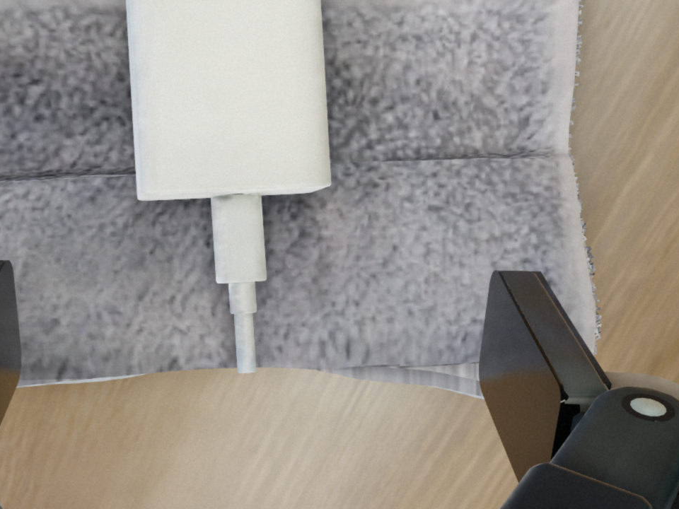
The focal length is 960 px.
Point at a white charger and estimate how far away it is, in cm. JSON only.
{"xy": [233, 71], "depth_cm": 18.5}
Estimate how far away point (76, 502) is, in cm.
28.5
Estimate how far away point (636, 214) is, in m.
0.249
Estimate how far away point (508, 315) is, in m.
0.142
